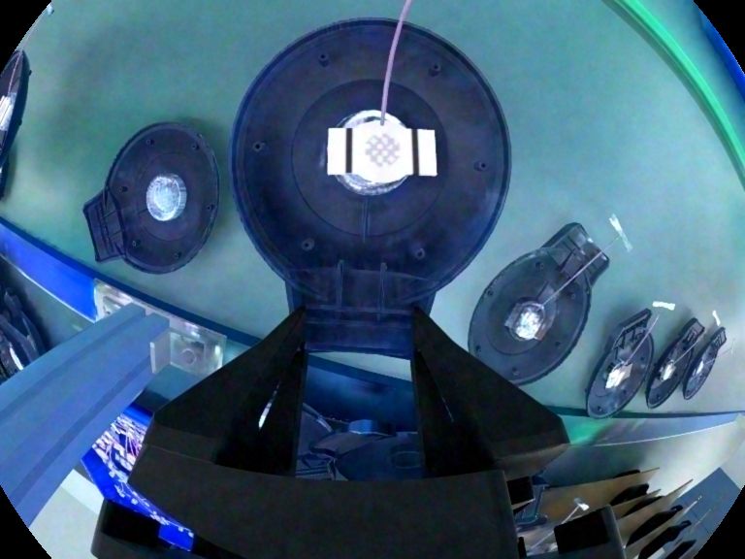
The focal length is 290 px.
The dark round housing at (617,360) right of the gripper? Format: JSON
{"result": true}
how far in front of the tool tip is the dark round housing at (617,360), along the approach
Report lengths in centimeters. Format: JSON
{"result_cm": 3.7}
